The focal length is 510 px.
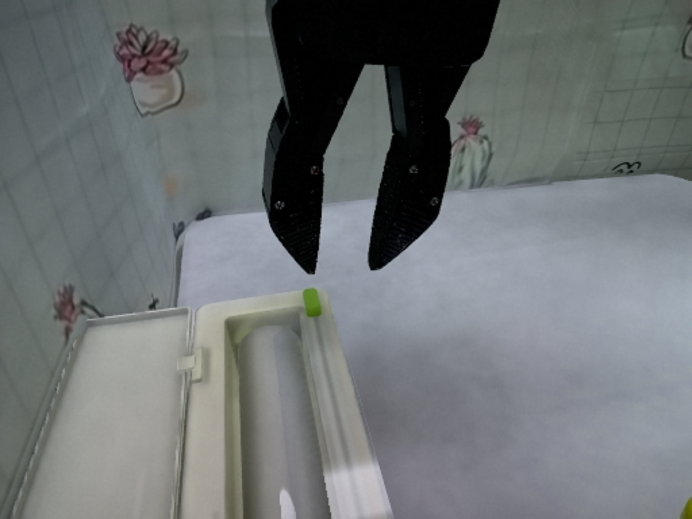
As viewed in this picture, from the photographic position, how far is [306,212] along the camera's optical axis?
9.93 inches

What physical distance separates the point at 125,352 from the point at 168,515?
118 millimetres

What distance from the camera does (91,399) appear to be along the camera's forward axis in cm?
28.0

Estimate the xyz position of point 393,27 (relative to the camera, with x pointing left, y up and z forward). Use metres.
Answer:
(-0.018, 0.088, 0.193)

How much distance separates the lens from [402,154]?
0.257 metres

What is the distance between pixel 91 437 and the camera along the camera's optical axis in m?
0.259

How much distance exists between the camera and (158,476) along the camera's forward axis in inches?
9.44

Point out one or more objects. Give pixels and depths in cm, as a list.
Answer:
- wrap roll [254, 366]: 31.0 cm

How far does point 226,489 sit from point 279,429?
0.044 metres

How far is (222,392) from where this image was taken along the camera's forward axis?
27.7 centimetres

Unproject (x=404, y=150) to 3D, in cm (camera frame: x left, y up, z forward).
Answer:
(-2.9, 5.4, 25.3)

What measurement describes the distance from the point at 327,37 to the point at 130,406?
0.214 meters

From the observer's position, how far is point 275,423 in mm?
272

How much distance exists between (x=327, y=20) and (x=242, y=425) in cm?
21.3

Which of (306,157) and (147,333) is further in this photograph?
(147,333)

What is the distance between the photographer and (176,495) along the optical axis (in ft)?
0.746

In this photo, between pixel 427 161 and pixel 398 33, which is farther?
pixel 427 161

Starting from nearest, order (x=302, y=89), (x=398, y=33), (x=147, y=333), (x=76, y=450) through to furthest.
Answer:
(x=398, y=33) < (x=302, y=89) < (x=76, y=450) < (x=147, y=333)
